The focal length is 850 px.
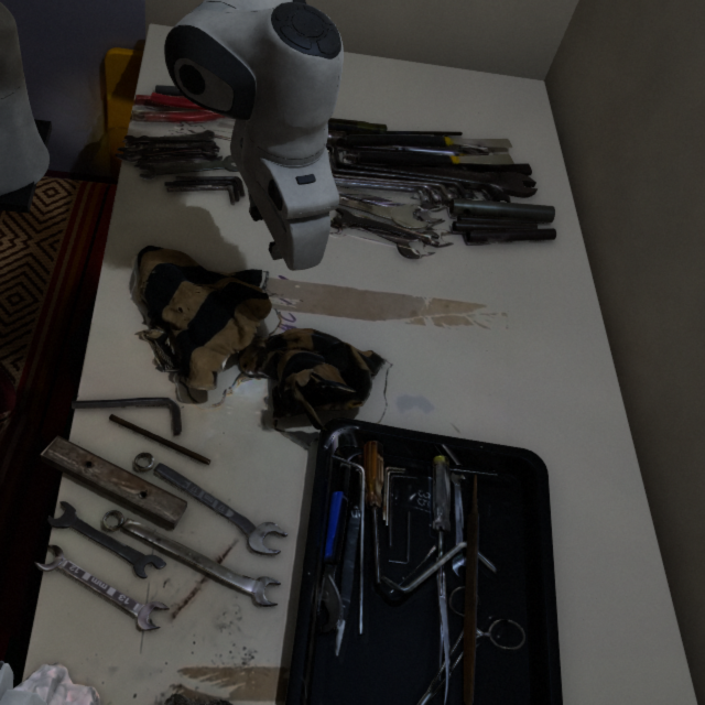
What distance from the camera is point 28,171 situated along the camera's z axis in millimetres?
1131

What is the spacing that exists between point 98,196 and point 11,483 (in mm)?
612

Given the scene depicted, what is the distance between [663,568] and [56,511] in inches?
27.17

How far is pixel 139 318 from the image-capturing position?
106.1 centimetres

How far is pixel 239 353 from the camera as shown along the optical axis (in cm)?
104.2

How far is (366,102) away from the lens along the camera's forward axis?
1392 mm

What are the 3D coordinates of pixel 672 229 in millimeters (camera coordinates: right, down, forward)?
(403, -155, 1067)

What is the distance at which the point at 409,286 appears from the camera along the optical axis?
1.175 meters

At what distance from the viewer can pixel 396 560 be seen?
3.033 feet

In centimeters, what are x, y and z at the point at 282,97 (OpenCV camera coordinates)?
(-6.7, -24.6, 81.7)

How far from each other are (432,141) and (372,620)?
763 millimetres

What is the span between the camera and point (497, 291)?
3.939 feet

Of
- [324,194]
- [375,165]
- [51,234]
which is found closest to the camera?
[324,194]

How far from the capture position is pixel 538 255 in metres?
1.258

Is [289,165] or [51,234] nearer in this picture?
[289,165]

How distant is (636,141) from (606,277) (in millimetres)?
194

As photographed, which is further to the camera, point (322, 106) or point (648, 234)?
point (648, 234)
